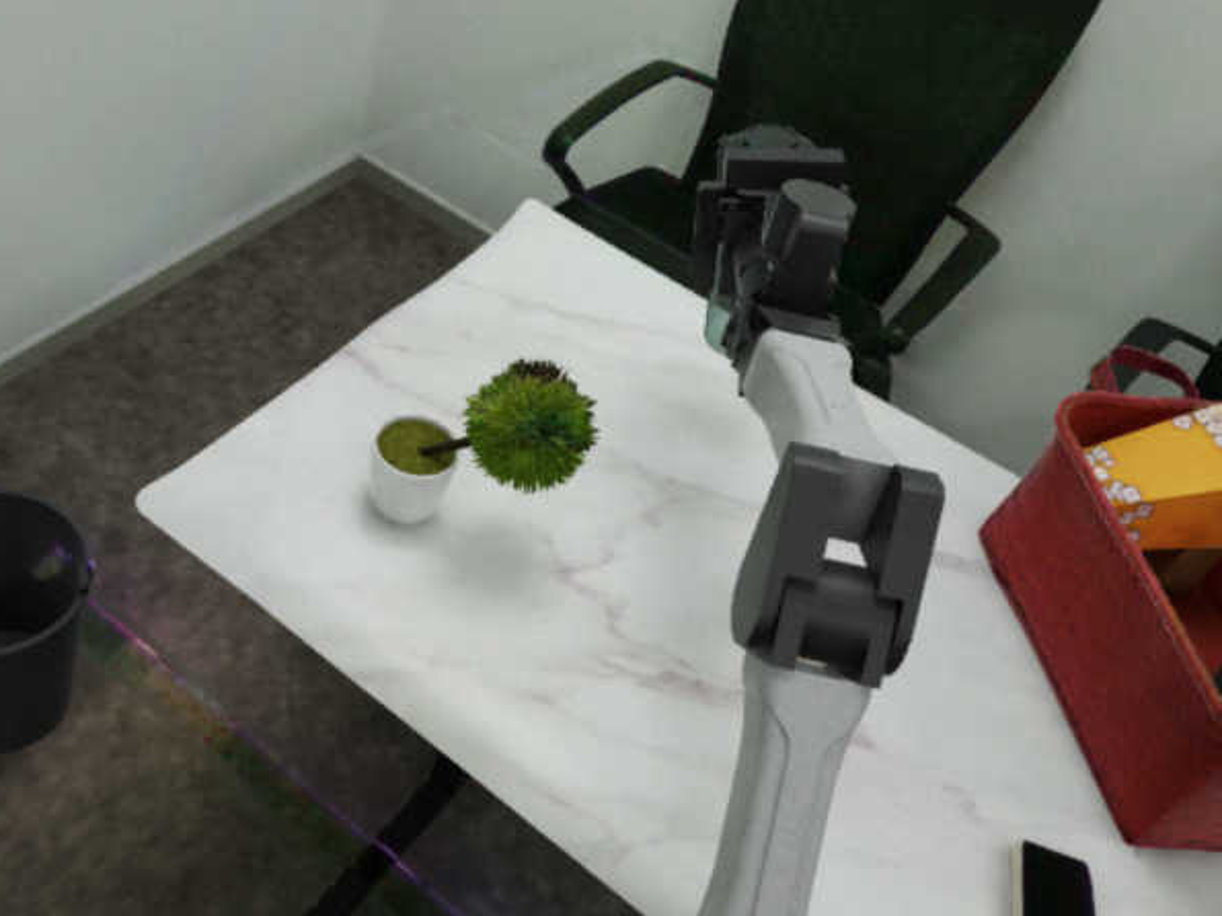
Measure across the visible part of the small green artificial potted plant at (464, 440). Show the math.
True size ≈ 19.5 cm
Endpoints: (369, 462), (593, 411)
Apparent size = sqrt((593 - 369)^2 + (462 - 411)^2) = 230 px
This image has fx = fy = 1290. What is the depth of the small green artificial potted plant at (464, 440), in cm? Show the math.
Depth = focal length * true size / apparent size = 1290 * 19.5 / 230 = 109.4 cm
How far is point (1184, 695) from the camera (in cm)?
97.5
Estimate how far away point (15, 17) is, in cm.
176.7
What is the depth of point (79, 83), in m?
1.936
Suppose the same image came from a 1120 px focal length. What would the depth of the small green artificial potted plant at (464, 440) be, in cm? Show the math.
Depth = focal length * true size / apparent size = 1120 * 19.5 / 230 = 95.0 cm
